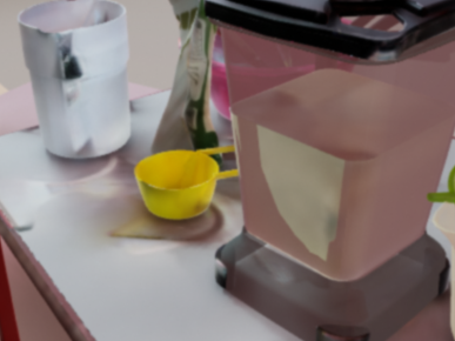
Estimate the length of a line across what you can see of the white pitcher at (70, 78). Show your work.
Physical span ≈ 11.1 cm
Endpoints: (30, 82), (128, 73)
Span in pixels = √((128 - 30)² + (82 - 73)²) = 98 px
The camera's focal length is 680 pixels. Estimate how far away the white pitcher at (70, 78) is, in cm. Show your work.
Distance = focal length × physical span / span in pixels = 680 × 11.1 / 98 = 77.0 cm
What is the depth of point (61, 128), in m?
0.783
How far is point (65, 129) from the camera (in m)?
0.783
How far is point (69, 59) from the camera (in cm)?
73.4
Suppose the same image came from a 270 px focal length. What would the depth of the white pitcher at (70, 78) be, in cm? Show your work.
Distance = focal length × physical span / span in pixels = 270 × 11.1 / 98 = 30.6 cm
